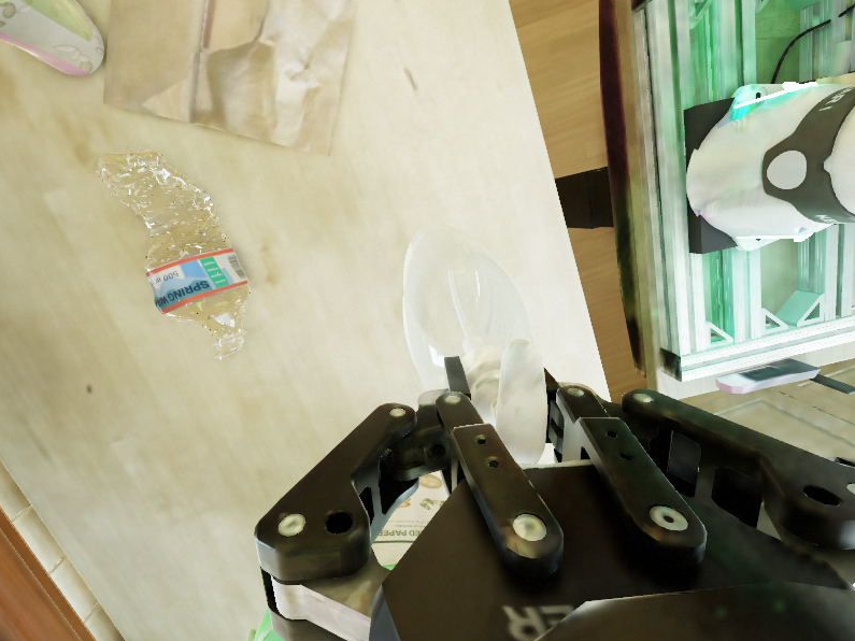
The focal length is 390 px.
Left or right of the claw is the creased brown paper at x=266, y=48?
left

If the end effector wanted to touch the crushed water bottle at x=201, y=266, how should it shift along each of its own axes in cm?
21.6 left; 2.2 up; 18.4 forward

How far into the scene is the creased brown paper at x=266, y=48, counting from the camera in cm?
34.1

